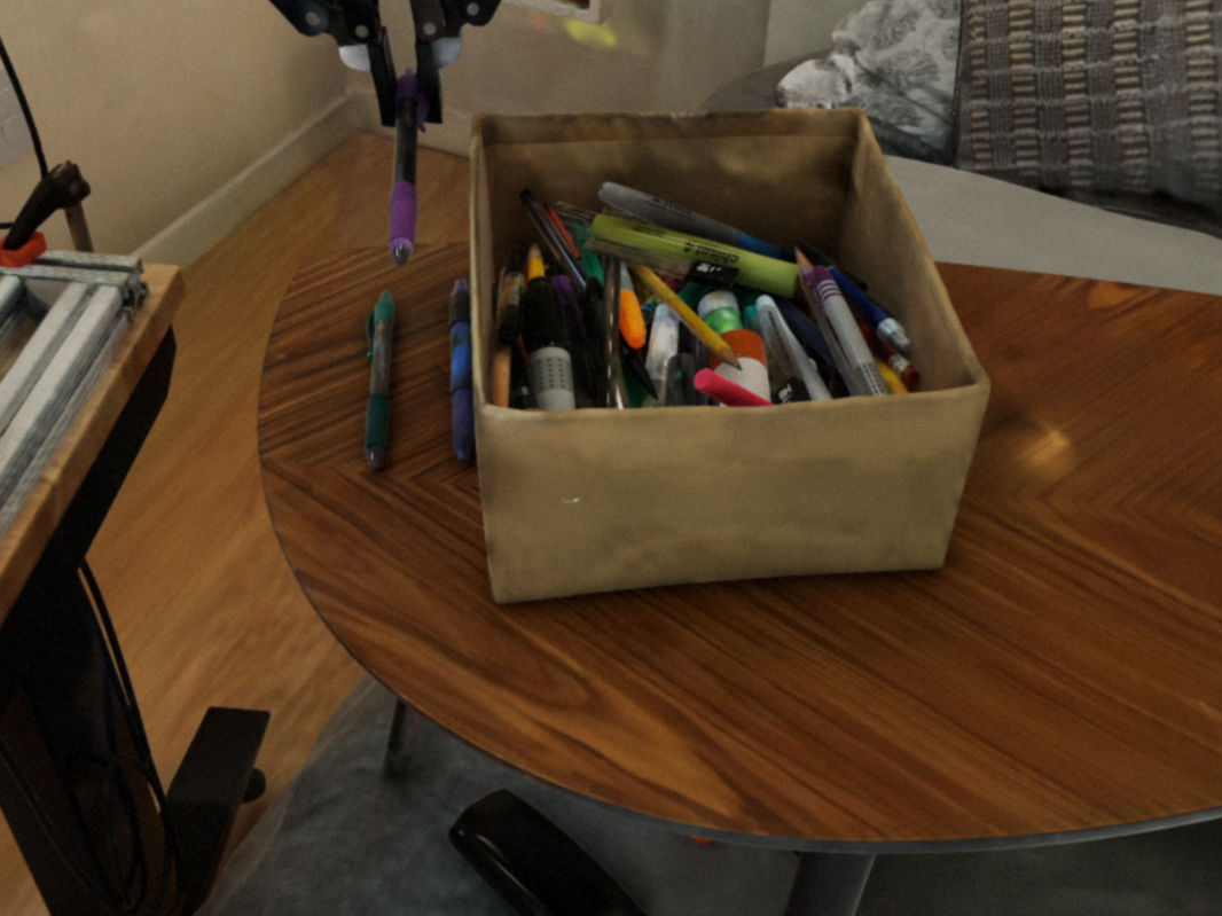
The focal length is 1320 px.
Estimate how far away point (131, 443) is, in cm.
103.8
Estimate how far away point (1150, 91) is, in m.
1.55
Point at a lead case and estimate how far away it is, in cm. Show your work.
Position in the image: (719, 275)
Endpoints: (583, 243), (734, 280)
Span in the image = √((734 − 583)² + (280 − 243)²) = 155 px
Physical span ≈ 8.0 cm
Depth = focal length × physical span ÷ span in the image = 1320 × 8.0 ÷ 155 = 68.1 cm
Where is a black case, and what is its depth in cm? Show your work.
Position in the image: (523, 837)
Endpoints: (512, 909), (576, 840)
Span in the image = √((576 − 512)² + (909 − 840)²) = 94 px
Physical span ≈ 6.5 cm
Depth = focal length × physical span ÷ span in the image = 1320 × 6.5 ÷ 94 = 91.3 cm
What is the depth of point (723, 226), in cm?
68.4
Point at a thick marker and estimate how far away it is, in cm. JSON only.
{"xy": [556, 361], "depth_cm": 58.7}
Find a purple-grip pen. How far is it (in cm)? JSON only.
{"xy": [402, 247], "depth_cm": 49.3}
